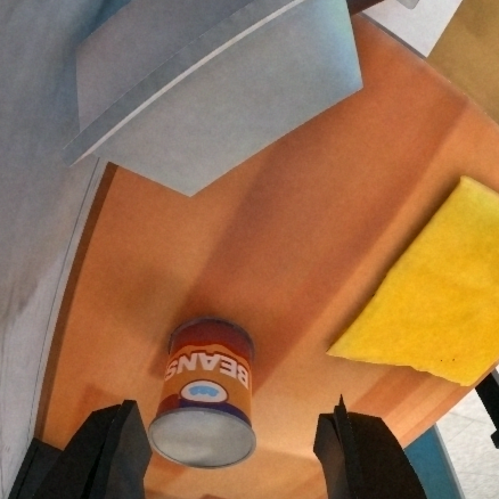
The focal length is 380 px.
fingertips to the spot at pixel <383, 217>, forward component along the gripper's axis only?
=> Roughly 3.4 in.
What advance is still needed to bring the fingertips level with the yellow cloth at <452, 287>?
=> About 3.2 in along the axis.
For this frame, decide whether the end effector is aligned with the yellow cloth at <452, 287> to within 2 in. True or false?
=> false
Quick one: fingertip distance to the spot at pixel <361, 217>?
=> The fingertips are 4.1 in from the spot at pixel <361, 217>.
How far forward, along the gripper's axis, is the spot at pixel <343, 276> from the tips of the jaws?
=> 3.4 in in the pointing direction.
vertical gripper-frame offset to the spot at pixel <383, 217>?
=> Nudge it 1.3 in up.
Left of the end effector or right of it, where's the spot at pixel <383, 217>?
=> That's right.
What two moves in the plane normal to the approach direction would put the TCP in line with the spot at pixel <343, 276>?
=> About 1.8 in right and 0.1 in up.
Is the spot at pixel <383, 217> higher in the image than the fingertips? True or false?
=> True.
